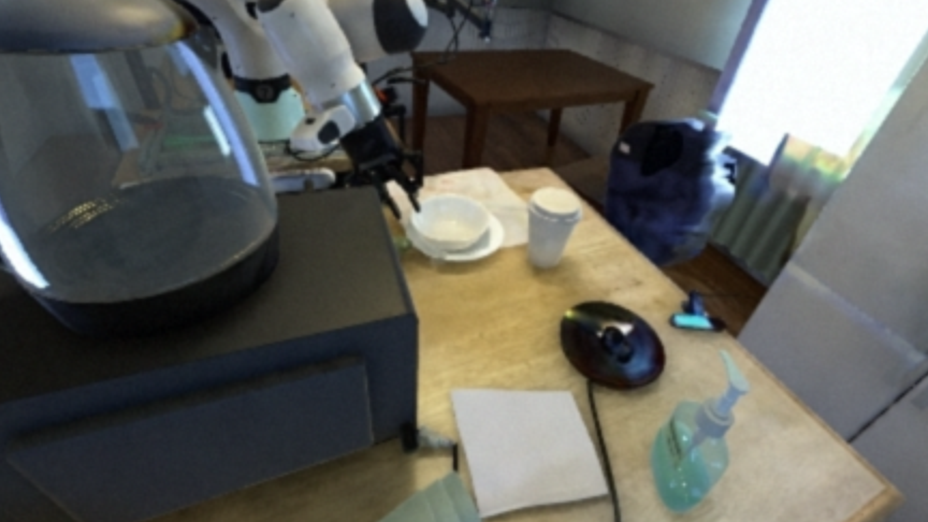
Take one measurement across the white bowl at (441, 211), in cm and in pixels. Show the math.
Physical size ≈ 13.9 cm
Opposite edges: (410, 221), (489, 221)
Apparent size = 489 - 410 = 79 px
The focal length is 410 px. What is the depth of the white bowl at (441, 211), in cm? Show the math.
Depth = focal length × physical size / apparent size = 410 × 13.9 / 79 = 72.1 cm
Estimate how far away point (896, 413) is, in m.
1.132
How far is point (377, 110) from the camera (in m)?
0.574
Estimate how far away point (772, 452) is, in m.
0.483
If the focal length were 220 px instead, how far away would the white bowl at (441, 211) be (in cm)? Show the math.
Depth = focal length × physical size / apparent size = 220 × 13.9 / 79 = 38.7 cm
